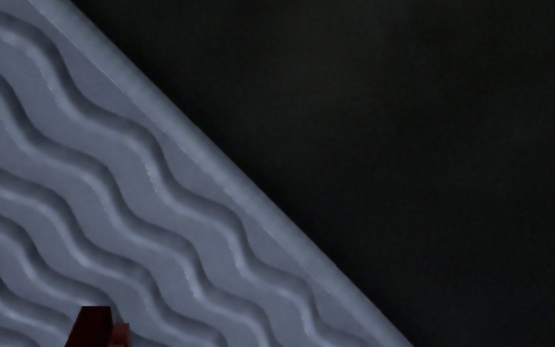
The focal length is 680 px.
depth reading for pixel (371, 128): 12.8 cm
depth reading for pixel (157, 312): 14.9 cm
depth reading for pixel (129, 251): 14.4 cm
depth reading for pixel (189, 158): 13.0 cm
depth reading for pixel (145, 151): 12.4 cm
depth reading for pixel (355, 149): 13.1 cm
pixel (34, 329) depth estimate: 15.8 cm
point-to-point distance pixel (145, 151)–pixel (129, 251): 3.0 cm
